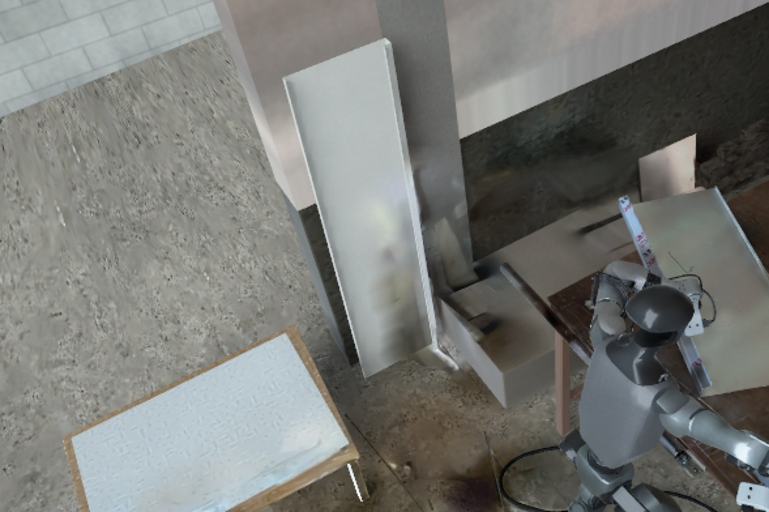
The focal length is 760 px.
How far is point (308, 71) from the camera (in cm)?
222.6
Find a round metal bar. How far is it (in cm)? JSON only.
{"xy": [539, 302], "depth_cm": 232.5}
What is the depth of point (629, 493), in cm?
190.9
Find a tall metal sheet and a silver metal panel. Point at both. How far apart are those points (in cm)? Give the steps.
Tall metal sheet: pixel (364, 209), depth: about 262.5 cm
Silver metal panel: pixel (755, 338), depth: about 213.5 cm
Gap across the image: about 122.1 cm
Depth gap = 262.5 - 213.5 = 49.0 cm
Distance = sqrt(gap across the image^2 + depth gap^2) = sqrt(122.1^2 + 49.0^2) = 131.6 cm
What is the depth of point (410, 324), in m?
3.081
